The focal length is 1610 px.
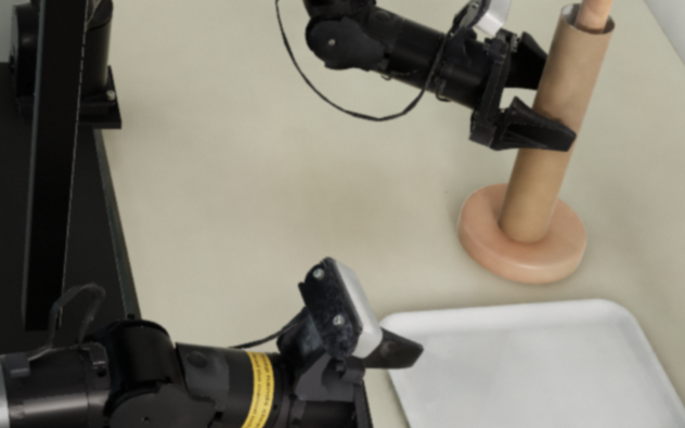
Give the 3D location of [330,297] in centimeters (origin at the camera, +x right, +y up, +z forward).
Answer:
(-0.8, -5.5, 104.9)

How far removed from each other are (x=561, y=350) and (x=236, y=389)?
526 mm

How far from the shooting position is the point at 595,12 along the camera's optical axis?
1418 millimetres

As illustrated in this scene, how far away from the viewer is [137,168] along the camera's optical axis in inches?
62.39

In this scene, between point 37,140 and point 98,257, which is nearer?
point 37,140

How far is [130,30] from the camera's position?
1761mm

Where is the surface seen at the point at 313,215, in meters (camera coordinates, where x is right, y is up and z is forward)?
(-0.028, -0.001, 1.578)

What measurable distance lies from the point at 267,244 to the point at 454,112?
0.326m

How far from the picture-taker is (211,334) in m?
1.428

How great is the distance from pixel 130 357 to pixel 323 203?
604 mm

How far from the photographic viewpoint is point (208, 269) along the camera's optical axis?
58.73 inches

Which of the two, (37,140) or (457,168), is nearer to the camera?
(37,140)

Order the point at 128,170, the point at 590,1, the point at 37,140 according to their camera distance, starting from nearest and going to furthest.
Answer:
the point at 37,140 → the point at 590,1 → the point at 128,170

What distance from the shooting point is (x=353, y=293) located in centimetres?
105.4

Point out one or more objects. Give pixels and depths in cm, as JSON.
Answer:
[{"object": "paper towel holder", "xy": [508, 264], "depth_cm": 154.5}, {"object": "white tray", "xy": [571, 396], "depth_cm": 144.1}]

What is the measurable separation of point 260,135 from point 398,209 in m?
0.168

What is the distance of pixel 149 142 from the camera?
161.9 cm

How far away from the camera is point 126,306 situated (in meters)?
2.483
